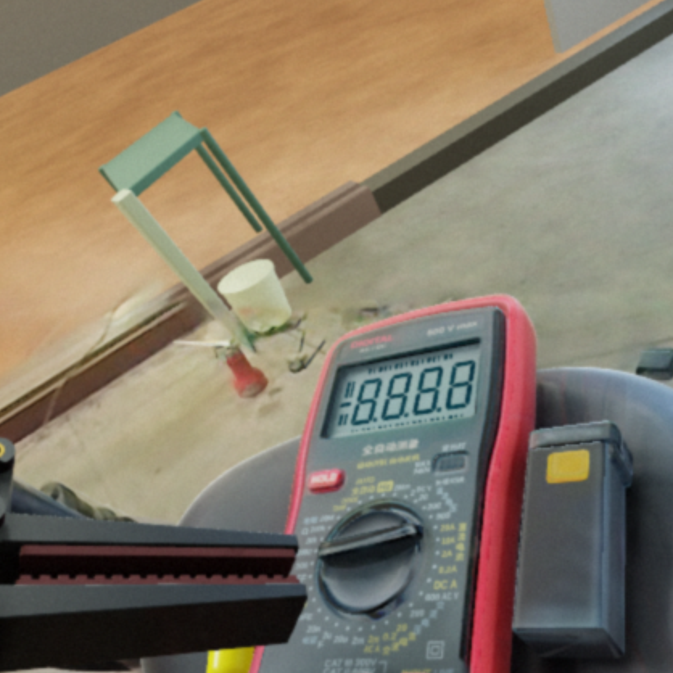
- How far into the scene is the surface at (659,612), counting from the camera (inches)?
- 8 in
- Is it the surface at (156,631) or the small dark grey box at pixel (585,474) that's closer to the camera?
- the surface at (156,631)
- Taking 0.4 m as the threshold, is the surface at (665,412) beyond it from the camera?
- nope
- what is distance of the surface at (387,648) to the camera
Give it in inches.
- 9 in
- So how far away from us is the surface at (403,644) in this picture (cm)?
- 22 cm
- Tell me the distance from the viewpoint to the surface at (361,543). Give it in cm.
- 24 cm
